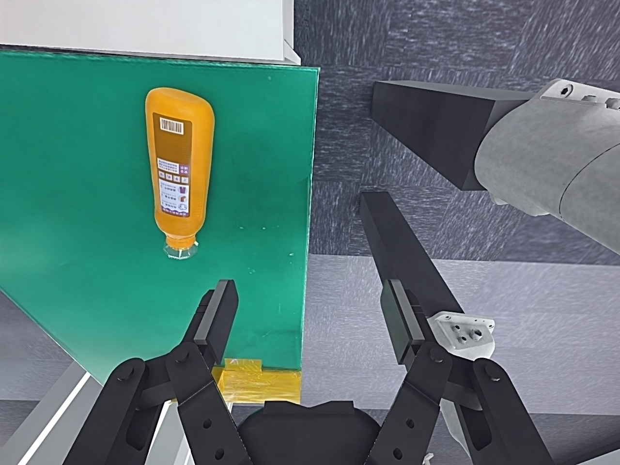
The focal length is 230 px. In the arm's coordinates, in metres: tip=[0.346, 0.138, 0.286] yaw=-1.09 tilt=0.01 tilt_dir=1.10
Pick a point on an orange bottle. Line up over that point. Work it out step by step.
Orange bottle: pixel (185, 156)
Spot straight below the gripper: (310, 145)
Offset right in the picture ≈ -0.182 m
Offset up in the picture ≈ 0.004 m
Picture right, in the arm's axes = (cos(yaw), sin(yaw)) = (cos(-1.09), sin(-1.09)) = (0.462, -0.887)
Picture up, in the arm's axes = (-sin(yaw), cos(yaw)) = (0.887, 0.462)
Move = offset right × picture right + offset up × picture up = -0.182 × (0.462, -0.887) + 0.004 × (0.887, 0.462) = (-0.081, 0.163) m
Goal = tip + move = (0.346, 0.138) + (-0.081, 0.163) = (0.265, 0.301) m
Length of the move = √((-0.081)² + 0.163²) = 0.182 m
Already lined up (within 0.02 m)? 0.182 ≥ 0.02, so no
